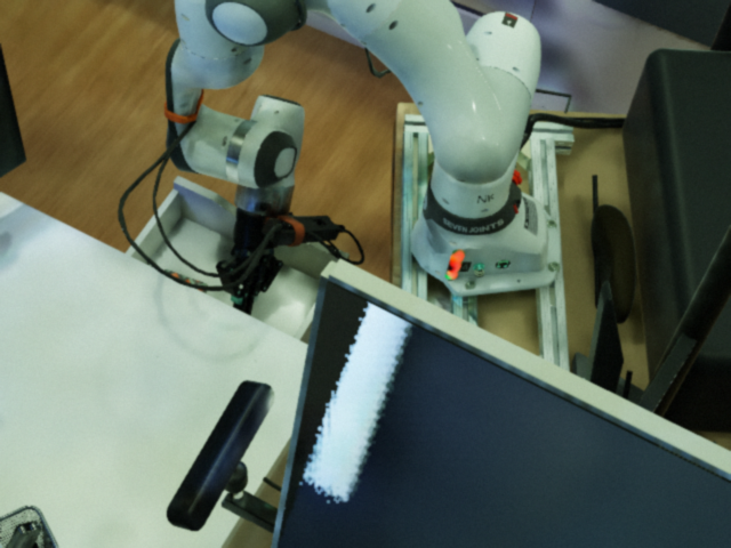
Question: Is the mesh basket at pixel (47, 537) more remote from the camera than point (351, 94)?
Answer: No.

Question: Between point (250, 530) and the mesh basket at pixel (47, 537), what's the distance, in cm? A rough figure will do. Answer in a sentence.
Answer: Between point (250, 530) and the mesh basket at pixel (47, 537), the distance is 59cm.

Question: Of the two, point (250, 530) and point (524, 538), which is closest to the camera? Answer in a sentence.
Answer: Out of point (250, 530) and point (524, 538), closest to the camera is point (524, 538).

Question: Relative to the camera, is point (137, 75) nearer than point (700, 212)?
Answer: No.

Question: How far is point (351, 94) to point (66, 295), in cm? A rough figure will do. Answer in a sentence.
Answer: Going straight from point (351, 94) to point (66, 295) covers 137cm.

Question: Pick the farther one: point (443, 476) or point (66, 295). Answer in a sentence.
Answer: Of point (443, 476) and point (66, 295), the one sitting further away is point (66, 295).

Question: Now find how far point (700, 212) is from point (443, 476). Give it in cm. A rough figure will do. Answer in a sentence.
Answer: The direct distance between point (443, 476) and point (700, 212) works out to 86cm.

